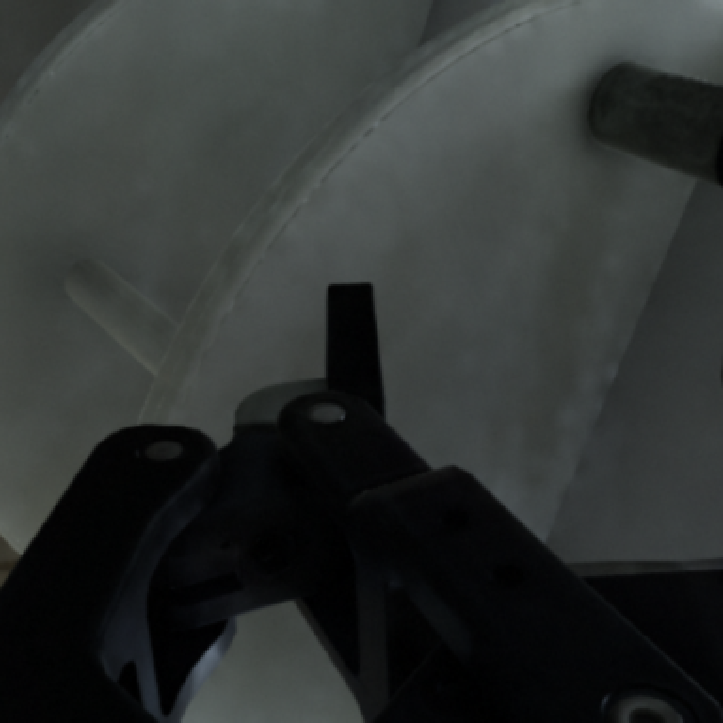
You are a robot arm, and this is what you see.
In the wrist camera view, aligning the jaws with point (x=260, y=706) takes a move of 7.5 cm left and 34.3 cm down.
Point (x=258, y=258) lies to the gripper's left.
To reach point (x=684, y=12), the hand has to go right.
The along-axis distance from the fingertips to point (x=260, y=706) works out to 26.0 cm.
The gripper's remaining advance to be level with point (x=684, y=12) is 39.3 cm.
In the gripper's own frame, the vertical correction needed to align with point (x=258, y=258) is 9.0 cm down.
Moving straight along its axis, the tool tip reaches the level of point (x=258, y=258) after 25.7 cm.
